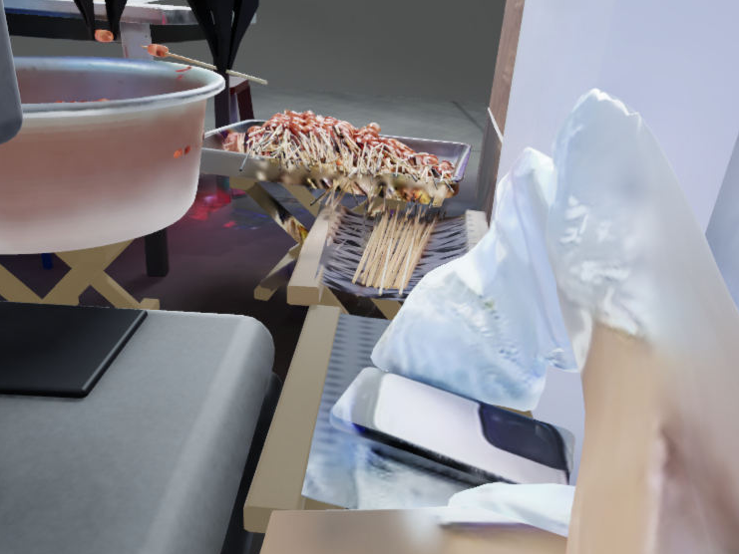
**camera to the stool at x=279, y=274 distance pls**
1.047 metres

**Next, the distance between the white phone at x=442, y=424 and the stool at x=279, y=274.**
0.688 metres

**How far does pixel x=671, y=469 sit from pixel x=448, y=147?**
0.998 metres

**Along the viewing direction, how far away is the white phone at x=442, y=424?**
0.406 metres

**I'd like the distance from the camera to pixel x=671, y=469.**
0.190 metres

